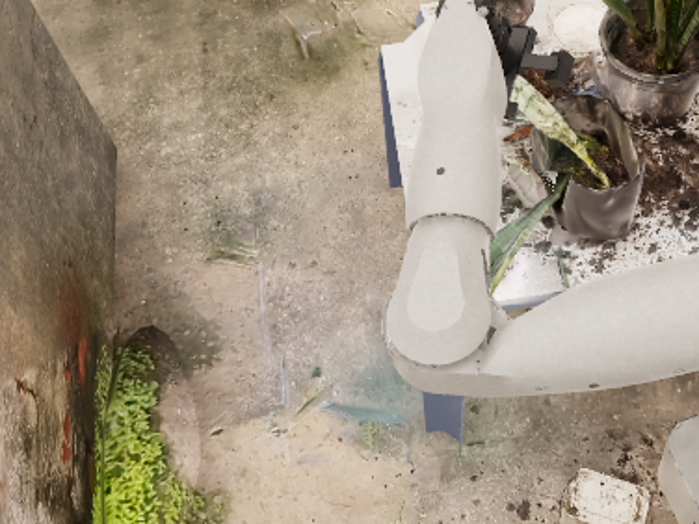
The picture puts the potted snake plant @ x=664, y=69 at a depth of 1.7 meters.
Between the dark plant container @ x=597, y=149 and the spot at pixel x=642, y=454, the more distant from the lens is the spot at pixel x=642, y=454.
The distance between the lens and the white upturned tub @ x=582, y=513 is 2.0 meters.
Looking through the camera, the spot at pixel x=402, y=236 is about 2.5 meters away.
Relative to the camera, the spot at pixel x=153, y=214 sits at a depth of 2.6 meters.
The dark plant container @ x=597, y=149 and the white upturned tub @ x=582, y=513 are 0.7 meters apart.
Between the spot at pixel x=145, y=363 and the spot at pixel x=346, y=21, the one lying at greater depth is the spot at pixel x=346, y=21.
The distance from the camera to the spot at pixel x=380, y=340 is 2.3 meters.
